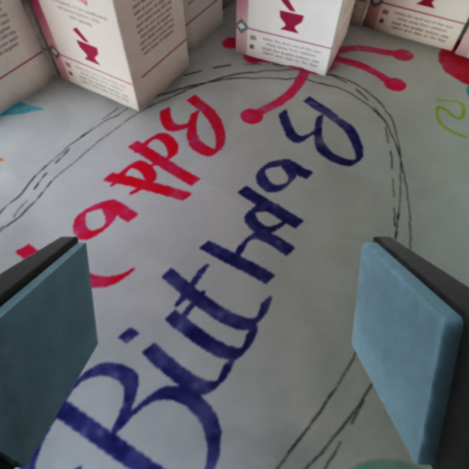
tool tip to the box at 34,21 along axis ... 7.0in
the spot at 319,48 distance from fingertips ... 8.8in
end effector aim correction toward the box at 34,21 ... Left 4.7in, up 3.9in
